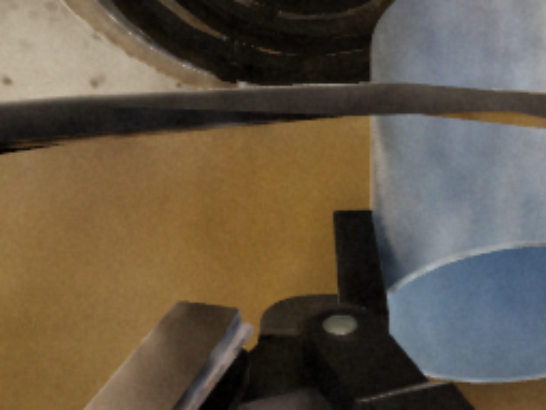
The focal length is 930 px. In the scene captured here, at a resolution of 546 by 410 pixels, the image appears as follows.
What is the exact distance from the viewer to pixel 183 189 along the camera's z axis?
0.238m

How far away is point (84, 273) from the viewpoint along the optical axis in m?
0.226

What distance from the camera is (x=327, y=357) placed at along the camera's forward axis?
0.117 m

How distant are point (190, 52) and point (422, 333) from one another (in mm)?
80

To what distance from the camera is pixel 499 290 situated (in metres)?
0.182

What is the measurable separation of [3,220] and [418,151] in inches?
4.95

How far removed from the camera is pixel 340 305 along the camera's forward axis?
5.03 inches

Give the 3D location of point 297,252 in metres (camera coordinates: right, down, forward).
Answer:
(0.006, 0.011, 0.223)

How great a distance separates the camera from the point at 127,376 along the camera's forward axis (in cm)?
10.8

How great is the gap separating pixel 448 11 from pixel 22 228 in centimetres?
12.3

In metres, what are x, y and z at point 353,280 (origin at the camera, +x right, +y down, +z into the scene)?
(0.012, 0.011, 0.141)

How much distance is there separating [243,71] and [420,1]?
4.9 centimetres

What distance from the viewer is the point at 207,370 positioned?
0.111 meters

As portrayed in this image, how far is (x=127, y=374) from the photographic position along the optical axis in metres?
0.109

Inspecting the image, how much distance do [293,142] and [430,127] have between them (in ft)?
0.294

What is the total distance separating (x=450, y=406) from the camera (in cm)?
9.9

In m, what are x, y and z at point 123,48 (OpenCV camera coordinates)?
(-0.034, -0.036, 0.211)
